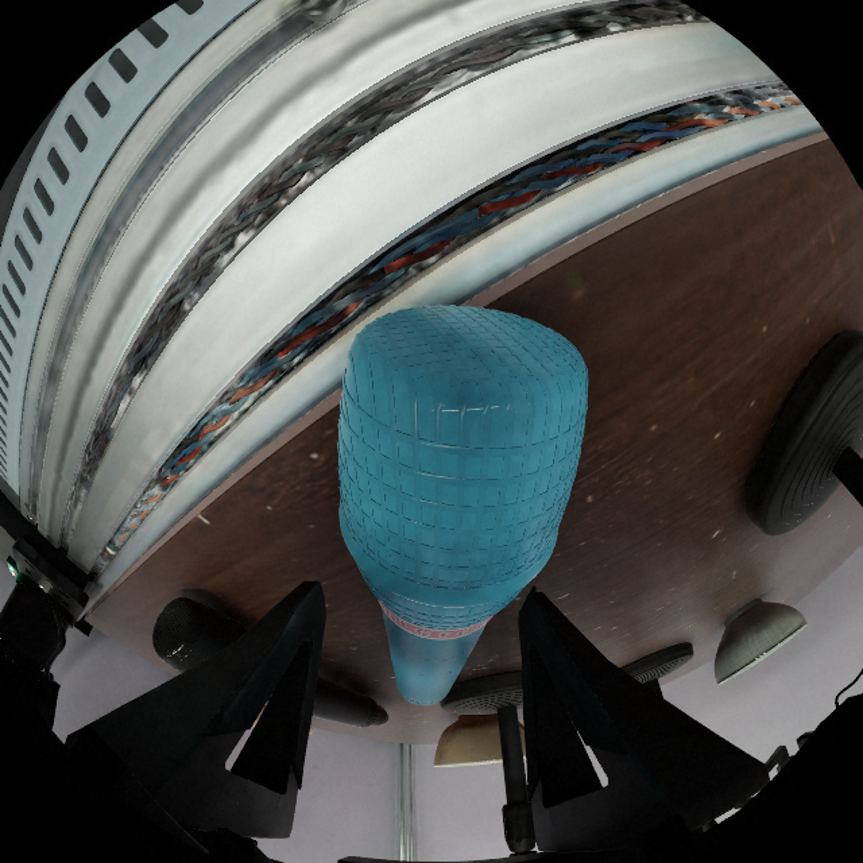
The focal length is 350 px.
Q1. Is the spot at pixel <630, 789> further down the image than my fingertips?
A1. Yes.

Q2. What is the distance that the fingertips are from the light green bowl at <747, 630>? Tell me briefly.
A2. roughly 32.9 cm

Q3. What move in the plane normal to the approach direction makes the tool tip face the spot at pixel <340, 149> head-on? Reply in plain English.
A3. 1.6 cm left and 11.4 cm up in the gripper's own frame.

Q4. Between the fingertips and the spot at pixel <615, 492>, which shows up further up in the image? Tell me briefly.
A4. In the image, the spot at pixel <615, 492> appears further up.

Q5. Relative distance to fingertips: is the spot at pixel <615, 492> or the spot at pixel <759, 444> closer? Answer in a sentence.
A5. My pick is the spot at pixel <615, 492>.

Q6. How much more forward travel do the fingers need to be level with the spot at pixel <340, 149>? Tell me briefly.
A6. 1.0 cm.

